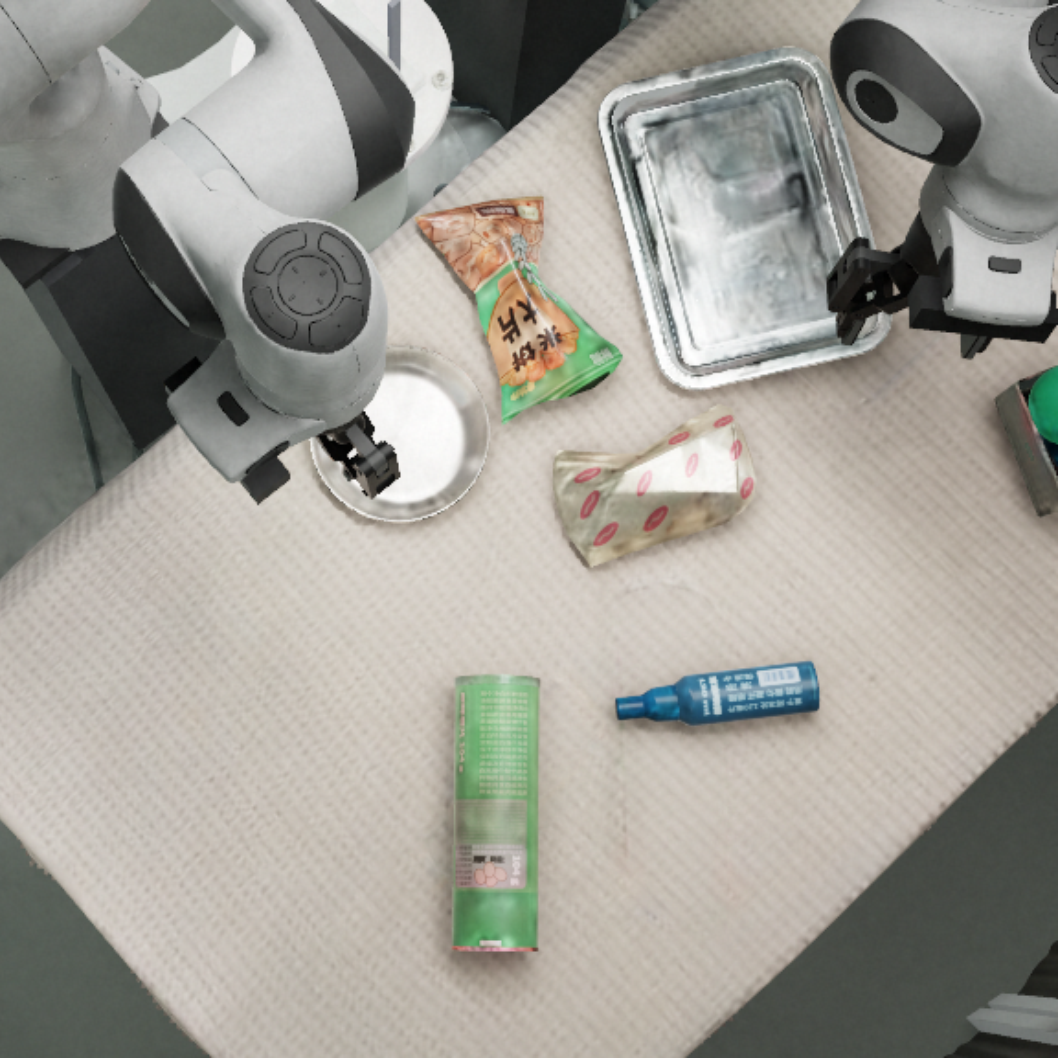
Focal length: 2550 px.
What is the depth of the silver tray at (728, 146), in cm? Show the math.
Physical span ~ 25.3 cm
Edge pixels: (705, 64), (782, 371)
Span in the image = sqrt((782 - 705)**2 + (371 - 64)**2) = 317 px
Distance = focal length * physical span / span in the image = 2550 * 25.3 / 317 = 203.5 cm
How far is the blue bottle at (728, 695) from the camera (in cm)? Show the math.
Physical span ~ 10.6 cm
Edge pixels: (678, 702), (818, 685)
Span in the image = sqrt((818 - 678)**2 + (702 - 685)**2) = 141 px
Distance = focal length * physical span / span in the image = 2550 * 10.6 / 141 = 191.7 cm
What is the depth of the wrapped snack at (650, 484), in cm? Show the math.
Physical span ~ 15.3 cm
Edge pixels: (558, 513), (749, 453)
Span in the image = sqrt((749 - 558)**2 + (513 - 453)**2) = 200 px
Distance = focal length * physical span / span in the image = 2550 * 15.3 / 200 = 195.1 cm
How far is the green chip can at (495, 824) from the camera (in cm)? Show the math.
Physical span ~ 19.6 cm
Edge pixels: (494, 951), (497, 683)
Span in the image = sqrt((497 - 494)**2 + (951 - 683)**2) = 268 px
Distance = focal length * physical span / span in the image = 2550 * 19.6 / 268 = 186.5 cm
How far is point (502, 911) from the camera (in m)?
1.87
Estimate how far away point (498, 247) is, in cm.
197.4
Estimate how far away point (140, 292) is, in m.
2.21
